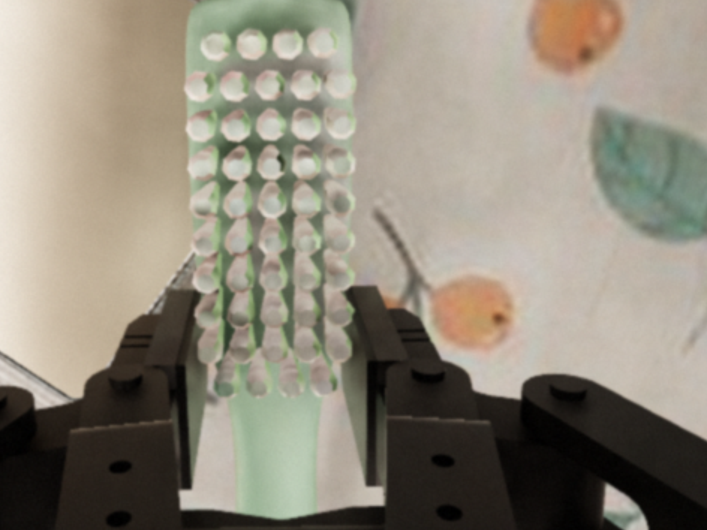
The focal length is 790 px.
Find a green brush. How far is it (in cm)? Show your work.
Position in the image: (282, 187)
Edges: (194, 250), (349, 250)
Size in the image = 349 − 194 = 155 px
Real size ≈ 2.7 cm
Depth = focal length × real size / size in the image = 790 × 2.7 / 155 = 13.8 cm
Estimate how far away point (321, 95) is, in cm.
14.6
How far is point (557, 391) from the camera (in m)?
0.107
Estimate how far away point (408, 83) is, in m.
0.196
